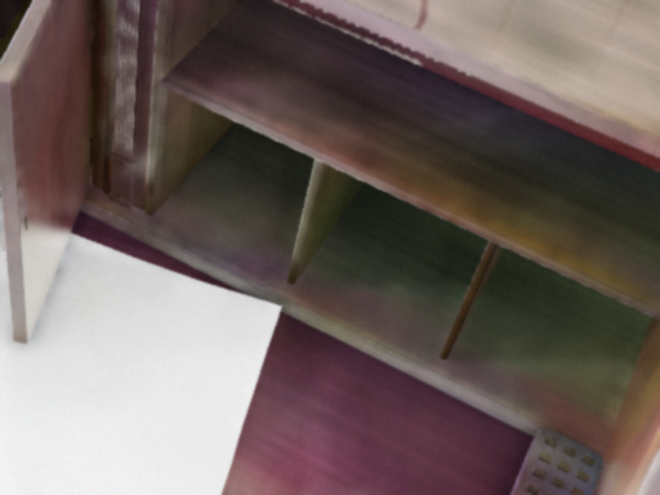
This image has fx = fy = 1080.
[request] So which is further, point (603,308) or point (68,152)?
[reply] point (603,308)
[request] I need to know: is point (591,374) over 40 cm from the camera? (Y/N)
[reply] Y
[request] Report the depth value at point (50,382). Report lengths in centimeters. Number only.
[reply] 68.4
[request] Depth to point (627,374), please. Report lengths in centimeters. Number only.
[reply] 76.3
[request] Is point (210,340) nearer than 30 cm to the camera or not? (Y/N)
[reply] N
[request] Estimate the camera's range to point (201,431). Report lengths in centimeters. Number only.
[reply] 68.0
